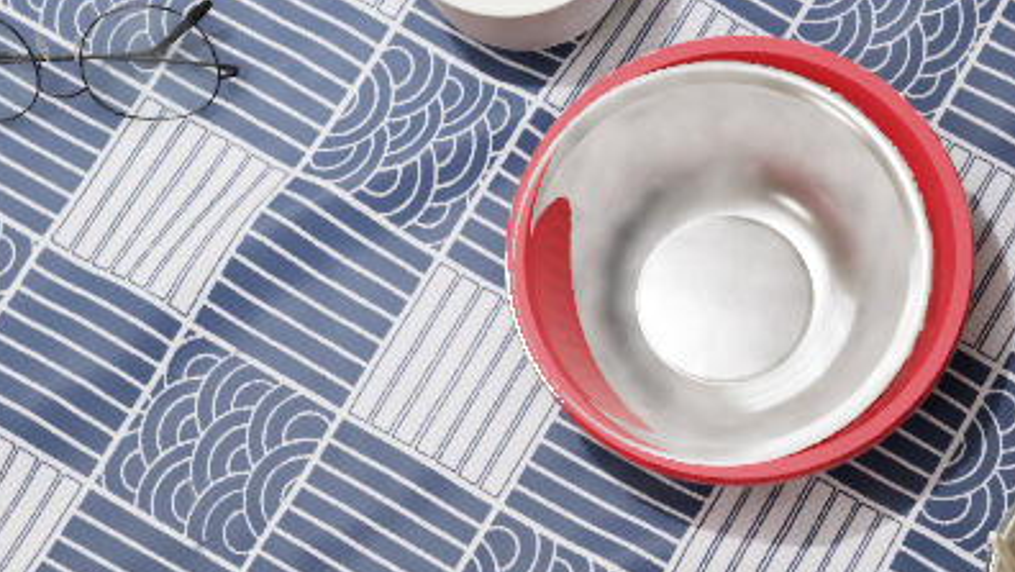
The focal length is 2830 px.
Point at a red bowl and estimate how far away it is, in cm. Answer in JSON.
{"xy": [539, 288], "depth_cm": 113.2}
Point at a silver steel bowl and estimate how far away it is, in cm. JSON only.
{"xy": [777, 268], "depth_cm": 118.1}
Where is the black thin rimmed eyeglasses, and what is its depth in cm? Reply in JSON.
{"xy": [183, 73], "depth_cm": 117.7}
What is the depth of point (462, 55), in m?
1.203
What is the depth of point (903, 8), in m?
1.208
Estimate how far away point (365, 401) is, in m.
1.166
